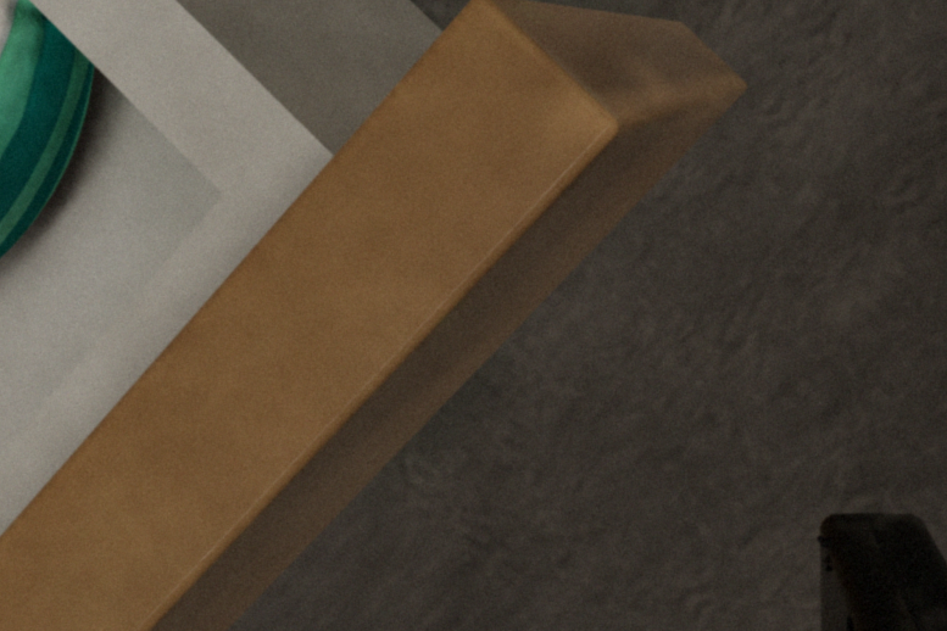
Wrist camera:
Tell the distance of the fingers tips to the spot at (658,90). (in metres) Roughly 0.062 m.
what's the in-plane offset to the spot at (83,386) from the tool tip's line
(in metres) 0.094 m left, 0.019 m up.
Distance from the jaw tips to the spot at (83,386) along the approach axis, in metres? Roughly 0.013 m.
